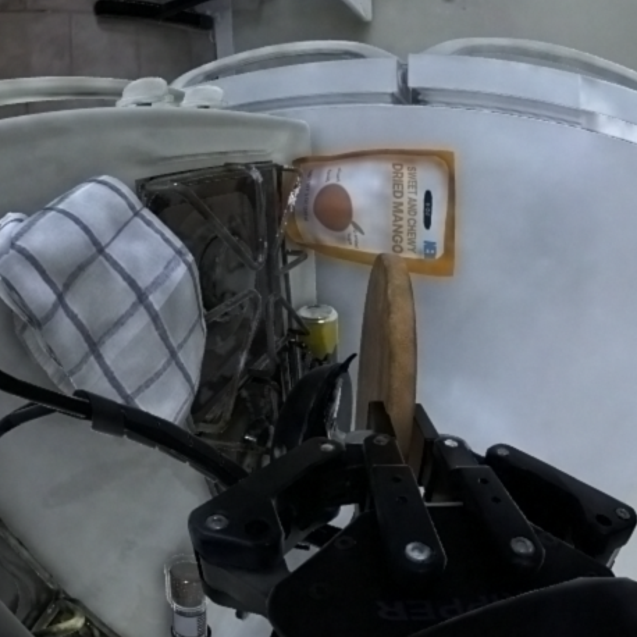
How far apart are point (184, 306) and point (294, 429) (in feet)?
0.63

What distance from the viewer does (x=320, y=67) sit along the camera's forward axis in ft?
1.45

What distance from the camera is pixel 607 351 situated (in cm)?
43.9

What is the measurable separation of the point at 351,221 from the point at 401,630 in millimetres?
405

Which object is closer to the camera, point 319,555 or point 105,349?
point 319,555

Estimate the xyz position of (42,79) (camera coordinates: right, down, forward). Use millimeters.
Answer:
(-243, -228, 236)

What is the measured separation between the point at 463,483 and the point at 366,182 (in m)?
0.37

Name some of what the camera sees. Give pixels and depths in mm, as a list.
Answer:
- grate [235,246]: 294 mm
- white checkered towel [96,241]: 166 mm
- round brown trivet [388,294]: 173 mm

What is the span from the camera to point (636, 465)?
18.49 inches

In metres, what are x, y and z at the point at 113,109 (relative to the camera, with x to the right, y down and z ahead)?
(-0.124, -0.134, 0.189)

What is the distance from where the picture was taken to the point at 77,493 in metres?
0.19

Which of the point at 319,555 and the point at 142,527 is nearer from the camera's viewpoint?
the point at 319,555

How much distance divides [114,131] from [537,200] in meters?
0.45

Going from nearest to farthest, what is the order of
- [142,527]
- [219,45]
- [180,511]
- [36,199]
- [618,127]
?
1. [36,199]
2. [142,527]
3. [180,511]
4. [618,127]
5. [219,45]

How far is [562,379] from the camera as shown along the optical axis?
483 mm

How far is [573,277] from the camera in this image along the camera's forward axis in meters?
0.43

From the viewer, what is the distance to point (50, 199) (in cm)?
17.4

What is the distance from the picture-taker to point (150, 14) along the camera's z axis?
3.431 ft
